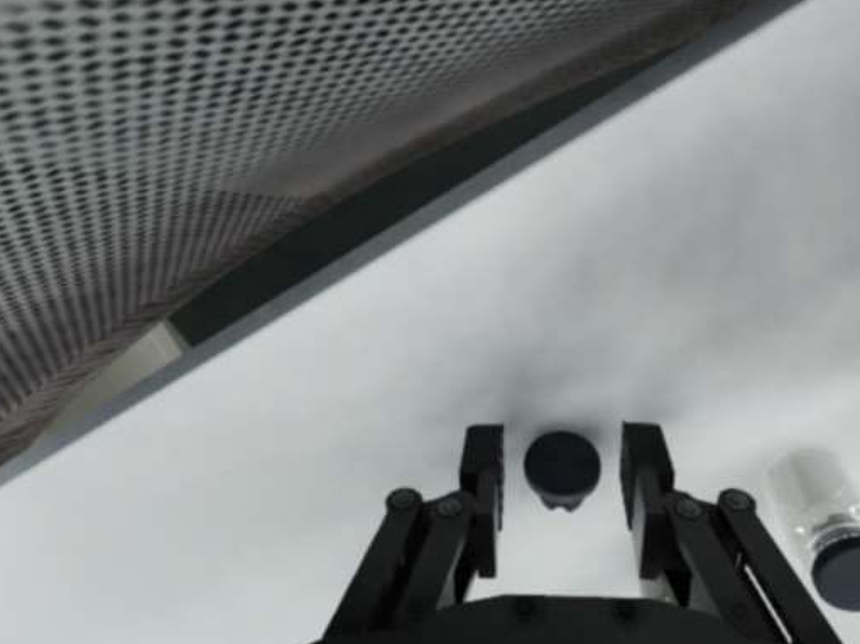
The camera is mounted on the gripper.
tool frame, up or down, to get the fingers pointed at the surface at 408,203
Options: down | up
down
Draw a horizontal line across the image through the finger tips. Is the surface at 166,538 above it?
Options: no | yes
no
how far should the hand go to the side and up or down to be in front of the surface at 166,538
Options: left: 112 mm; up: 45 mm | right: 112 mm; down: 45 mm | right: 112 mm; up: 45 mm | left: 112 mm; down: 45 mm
left: 112 mm; down: 45 mm
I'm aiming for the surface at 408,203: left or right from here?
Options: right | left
left
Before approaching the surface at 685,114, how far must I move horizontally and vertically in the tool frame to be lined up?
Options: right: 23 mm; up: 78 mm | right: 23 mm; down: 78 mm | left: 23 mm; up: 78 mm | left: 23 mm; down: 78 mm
right: 23 mm; up: 78 mm
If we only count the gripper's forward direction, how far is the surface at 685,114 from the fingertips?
14 mm.
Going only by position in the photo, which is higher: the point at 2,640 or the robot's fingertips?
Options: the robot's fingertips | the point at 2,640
the robot's fingertips
